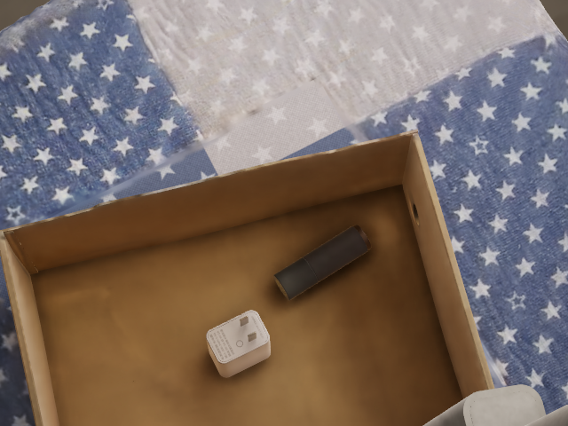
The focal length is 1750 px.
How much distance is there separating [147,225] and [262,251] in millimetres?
93

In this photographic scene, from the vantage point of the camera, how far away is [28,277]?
49.69 inches

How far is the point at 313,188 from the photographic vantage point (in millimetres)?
1252

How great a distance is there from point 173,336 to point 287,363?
85 millimetres

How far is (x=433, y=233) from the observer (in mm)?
1199

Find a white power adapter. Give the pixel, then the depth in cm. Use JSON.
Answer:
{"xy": [228, 346], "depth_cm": 120.9}

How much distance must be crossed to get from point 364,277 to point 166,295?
0.474ft

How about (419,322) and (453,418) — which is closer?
(453,418)

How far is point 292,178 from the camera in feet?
4.01

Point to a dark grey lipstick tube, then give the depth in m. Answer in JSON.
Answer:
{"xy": [334, 255], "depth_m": 1.253}

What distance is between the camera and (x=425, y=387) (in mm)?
1245

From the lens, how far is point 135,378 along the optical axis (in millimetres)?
1249

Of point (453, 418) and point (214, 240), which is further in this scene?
point (214, 240)

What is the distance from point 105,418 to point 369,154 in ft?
0.87

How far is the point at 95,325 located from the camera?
4.140 feet

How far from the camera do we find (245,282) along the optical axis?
1270mm

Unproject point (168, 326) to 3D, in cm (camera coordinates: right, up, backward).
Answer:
(-8.4, -8.2, -126.1)

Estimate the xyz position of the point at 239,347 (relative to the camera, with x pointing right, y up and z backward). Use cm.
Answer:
(-3.1, -9.3, -120.9)
